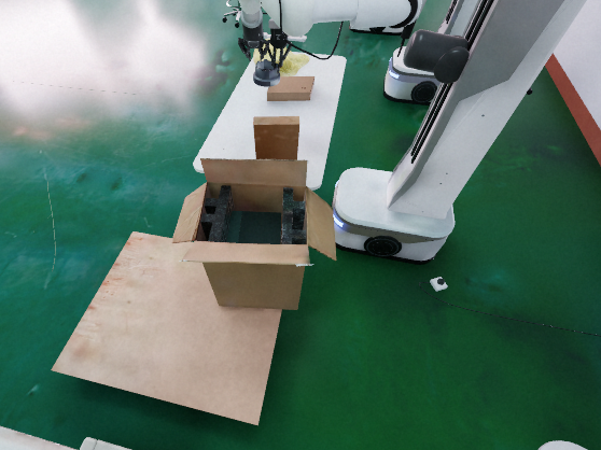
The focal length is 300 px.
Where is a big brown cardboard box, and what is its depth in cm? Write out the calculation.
Location: (265, 267)
Edge pixels: (174, 231), (334, 235)
Span in the image = √((334 - 174)² + (235 - 231)²) = 160 px
Real span ≈ 61.8 cm
Distance from the camera = focal length · real span / span in the image = 300 · 61.8 / 160 = 115.9 cm
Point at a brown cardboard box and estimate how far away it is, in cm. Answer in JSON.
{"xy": [295, 87], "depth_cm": 163.9}
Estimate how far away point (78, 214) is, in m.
2.135
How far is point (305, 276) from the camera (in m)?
1.818
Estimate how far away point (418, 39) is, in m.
1.081
